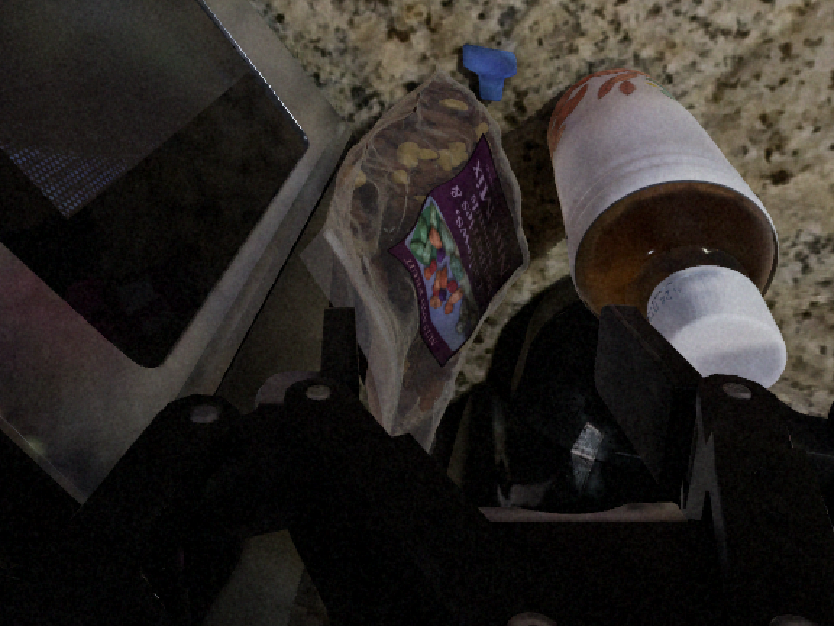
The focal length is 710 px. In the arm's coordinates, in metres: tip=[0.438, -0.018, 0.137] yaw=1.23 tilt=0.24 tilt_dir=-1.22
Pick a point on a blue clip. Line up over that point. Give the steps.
Blue clip: pixel (493, 67)
Where the gripper would land: (479, 104)
Offset right in the picture ≈ 0.005 m
Offset up in the picture ≈ 0.012 m
Picture right, in the arm's axes = (cos(yaw), sin(yaw)) = (cos(1.23), sin(1.23)) = (0.334, 0.942)
Picture up, in the arm's axes = (-sin(yaw), cos(yaw)) = (-0.942, 0.334)
Move = offset right × picture right + offset up × picture up = 0.005 × (0.334, 0.942) + 0.012 × (-0.942, 0.334) = (-0.010, 0.009) m
Target = tip + move = (0.438, -0.018) + (-0.010, 0.009) = (0.428, -0.009) m
Distance to move = √((-0.010)² + 0.009²) = 0.013 m
Already lined up (within 0.02 m)? 0.013 < 0.02, so yes
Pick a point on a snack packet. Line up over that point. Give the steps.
Snack packet: pixel (430, 281)
Where the gripper would land: (479, 104)
Offset right in the picture ≈ -0.016 m
Offset up in the picture ≈ -0.053 m
Picture right, in the arm's axes = (cos(yaw), sin(yaw)) = (cos(1.23), sin(1.23)) = (0.334, 0.942)
Picture up, in the arm's axes = (-sin(yaw), cos(yaw)) = (-0.942, 0.334)
Move = offset right × picture right + offset up × picture up = -0.016 × (0.334, 0.942) + (-0.053) × (-0.942, 0.334) = (0.045, -0.033) m
Target = tip + move = (0.438, -0.018) + (0.045, -0.033) = (0.483, -0.051) m
Distance to move = √(0.045² + (-0.033)²) = 0.056 m
Already lined up (within 0.02 m)? 0.056 ≥ 0.02, so no
